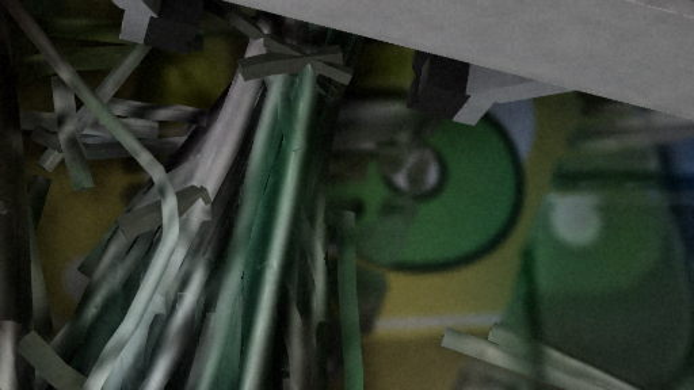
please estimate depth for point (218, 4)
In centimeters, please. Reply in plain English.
I'd estimate 32.3 cm.

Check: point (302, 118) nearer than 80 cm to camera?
Yes

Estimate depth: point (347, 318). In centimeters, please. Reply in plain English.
Somewhere near 32.1 cm.

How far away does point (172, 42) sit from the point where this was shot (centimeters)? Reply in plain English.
It's roughly 31.6 cm from the lens.

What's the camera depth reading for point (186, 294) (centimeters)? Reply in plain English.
The camera is 30.5 cm from point (186, 294).

